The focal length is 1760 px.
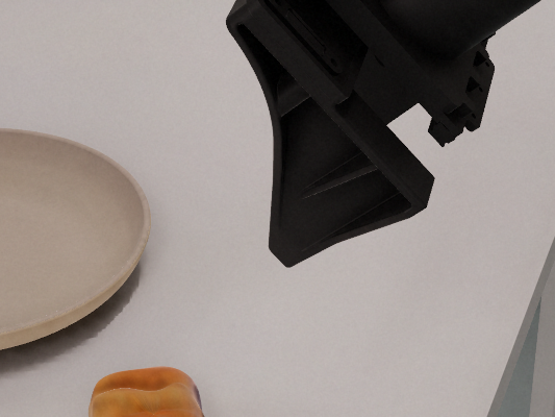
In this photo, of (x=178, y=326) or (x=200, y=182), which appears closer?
(x=178, y=326)

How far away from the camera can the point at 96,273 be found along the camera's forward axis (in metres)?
1.032

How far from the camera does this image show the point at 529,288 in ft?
3.381

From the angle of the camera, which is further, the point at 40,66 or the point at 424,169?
the point at 40,66

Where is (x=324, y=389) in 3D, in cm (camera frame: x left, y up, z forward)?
(-2.5, -9.8, 95.3)

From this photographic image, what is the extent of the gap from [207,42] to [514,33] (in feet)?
0.739

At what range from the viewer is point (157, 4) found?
52.52 inches

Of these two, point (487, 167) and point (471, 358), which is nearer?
point (471, 358)

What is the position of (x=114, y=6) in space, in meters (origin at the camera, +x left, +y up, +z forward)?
(0.123, 0.152, 1.331)

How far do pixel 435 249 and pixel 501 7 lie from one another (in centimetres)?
44.0

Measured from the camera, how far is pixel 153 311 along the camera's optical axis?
39.82 inches

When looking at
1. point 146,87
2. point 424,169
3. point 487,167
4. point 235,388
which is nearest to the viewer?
point 424,169

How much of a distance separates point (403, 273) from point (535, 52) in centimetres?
29.5

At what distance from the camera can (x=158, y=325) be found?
3.280 feet

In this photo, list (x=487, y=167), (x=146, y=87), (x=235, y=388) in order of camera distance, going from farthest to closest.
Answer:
(x=146, y=87) > (x=487, y=167) > (x=235, y=388)

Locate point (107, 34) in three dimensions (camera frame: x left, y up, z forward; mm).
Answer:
(124, 127, 1293)

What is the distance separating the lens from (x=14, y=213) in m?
1.086

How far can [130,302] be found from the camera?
3.340 ft

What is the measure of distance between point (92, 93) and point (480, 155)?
0.897ft

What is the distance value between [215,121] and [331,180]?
53.6 centimetres

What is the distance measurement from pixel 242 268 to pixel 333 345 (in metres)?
0.091

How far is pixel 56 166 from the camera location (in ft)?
3.651

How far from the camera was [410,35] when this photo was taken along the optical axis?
2.111 ft
